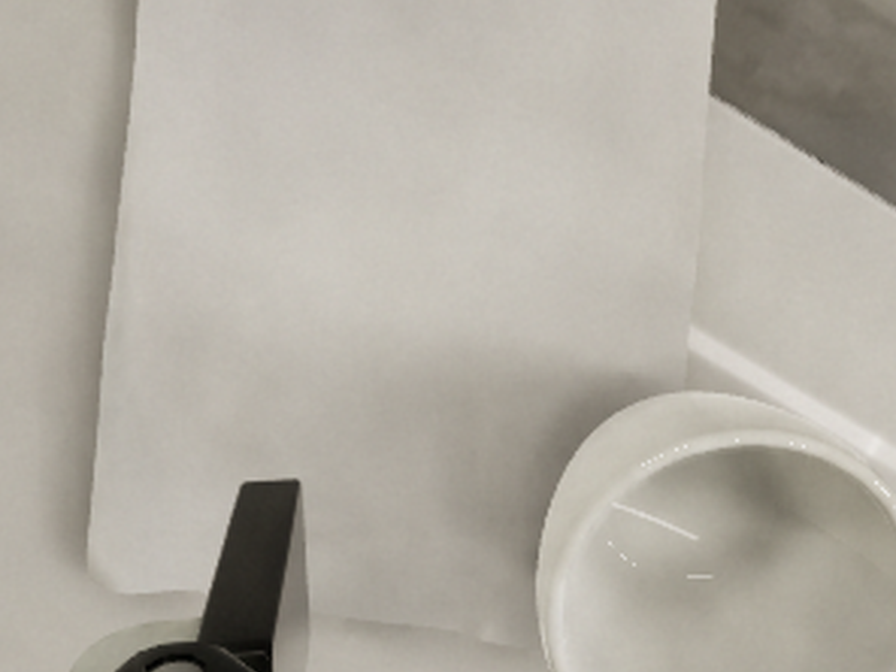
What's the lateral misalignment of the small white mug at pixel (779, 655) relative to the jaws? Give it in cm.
right: 3.8 cm
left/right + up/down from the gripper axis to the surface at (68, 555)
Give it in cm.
left: 9.7 cm / down: 4.9 cm
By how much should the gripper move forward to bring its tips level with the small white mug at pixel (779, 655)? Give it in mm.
55 mm
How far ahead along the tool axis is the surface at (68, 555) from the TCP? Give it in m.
0.077 m
